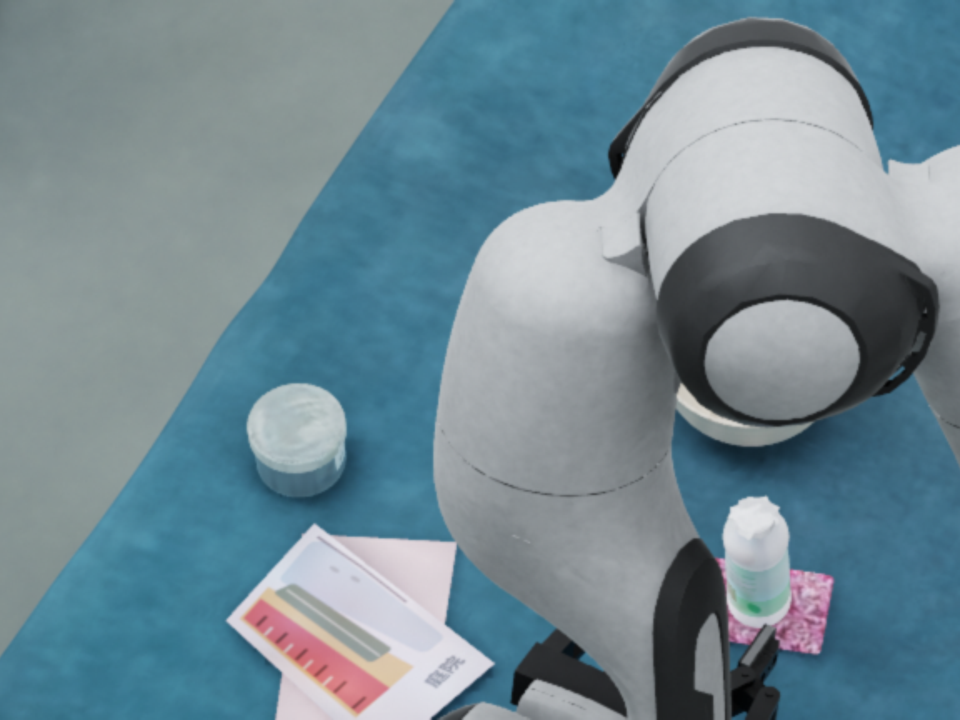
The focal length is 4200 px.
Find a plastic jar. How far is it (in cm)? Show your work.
Pixel: (317, 479)
Edge pixels: (261, 479), (344, 466)
Apparent size = sqrt((344 - 261)^2 + (479 - 466)^2) = 84 px
True size ≈ 5.0 cm
Depth = focal length * true size / apparent size = 4200 * 5.0 / 84 = 250.0 cm
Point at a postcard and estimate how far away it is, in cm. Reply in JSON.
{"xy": [359, 674], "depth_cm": 243.3}
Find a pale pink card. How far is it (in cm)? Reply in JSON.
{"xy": [432, 589], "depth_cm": 246.9}
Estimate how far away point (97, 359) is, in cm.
346.0
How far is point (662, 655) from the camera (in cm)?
196.4
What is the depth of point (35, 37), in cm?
366.2
